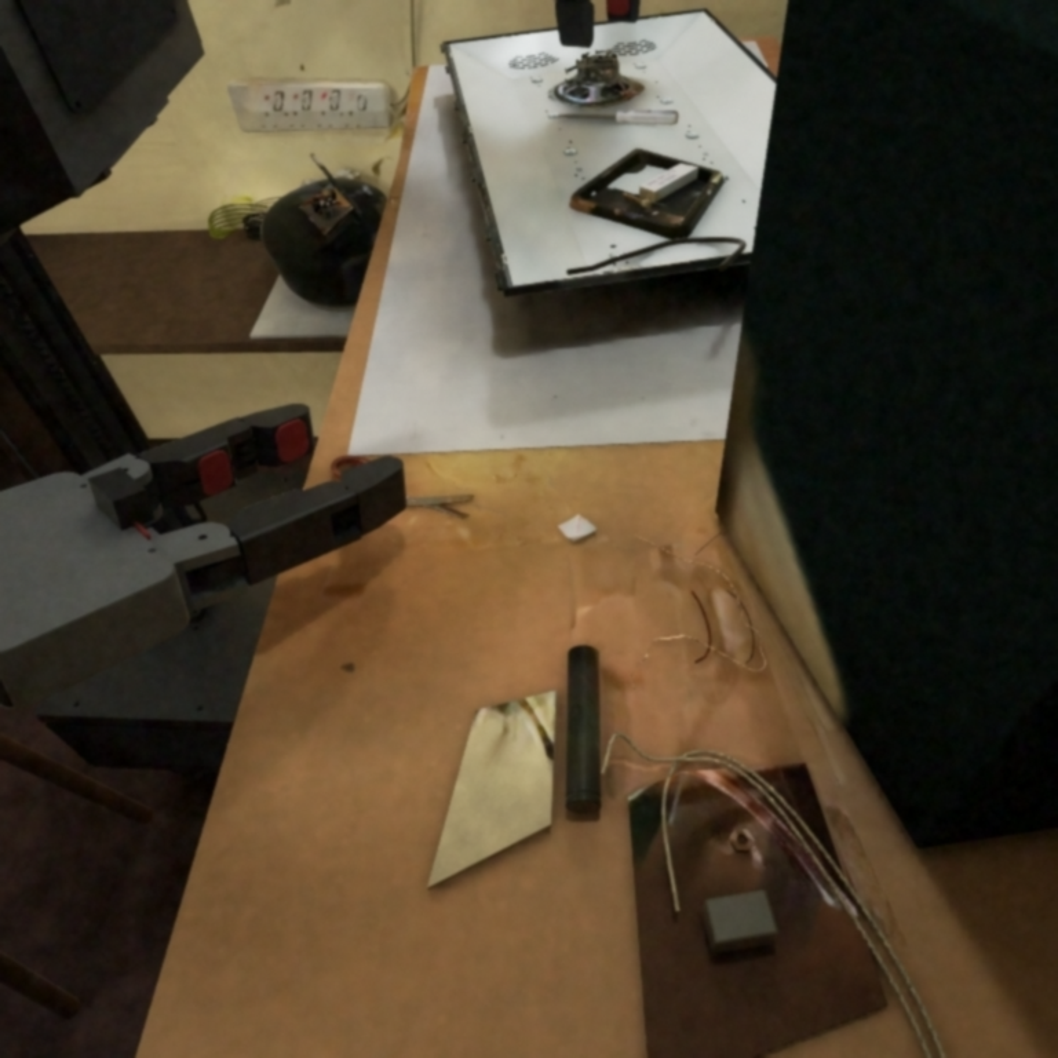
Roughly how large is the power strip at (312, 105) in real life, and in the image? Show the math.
Physical size ~ 30.0 cm
Endpoints: (233, 105), (389, 105)
Size in the image = 389 - 233 = 156 px
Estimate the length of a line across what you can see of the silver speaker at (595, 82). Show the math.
Physical size ~ 11.4 cm
Endpoints: (548, 91), (627, 77)
Size in the image = sqrt((627 - 548)**2 + (91 - 77)**2) = 80 px
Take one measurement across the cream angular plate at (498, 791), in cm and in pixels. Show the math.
Physical size ~ 6.5 cm
Endpoints: (457, 780), (552, 806)
Size in the image = sqrt((552 - 457)**2 + (806 - 780)**2) = 98 px
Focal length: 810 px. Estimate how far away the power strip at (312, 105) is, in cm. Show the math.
Depth = focal length * physical size / size in the image = 810 * 30.0 / 156 = 155.8 cm
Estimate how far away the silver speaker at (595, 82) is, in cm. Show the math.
Depth = focal length * physical size / size in the image = 810 * 11.4 / 80 = 115.4 cm
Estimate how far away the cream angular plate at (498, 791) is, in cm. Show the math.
Depth = focal length * physical size / size in the image = 810 * 6.5 / 98 = 53.7 cm
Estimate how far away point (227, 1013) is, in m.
0.457
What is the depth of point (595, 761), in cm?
51.8
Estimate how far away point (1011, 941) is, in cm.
45.2
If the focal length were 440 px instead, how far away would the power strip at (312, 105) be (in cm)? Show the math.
Depth = focal length * physical size / size in the image = 440 * 30.0 / 156 = 84.6 cm
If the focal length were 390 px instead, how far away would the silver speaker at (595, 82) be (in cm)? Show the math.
Depth = focal length * physical size / size in the image = 390 * 11.4 / 80 = 55.6 cm
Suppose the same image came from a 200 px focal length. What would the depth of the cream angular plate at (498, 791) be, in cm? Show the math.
Depth = focal length * physical size / size in the image = 200 * 6.5 / 98 = 13.3 cm
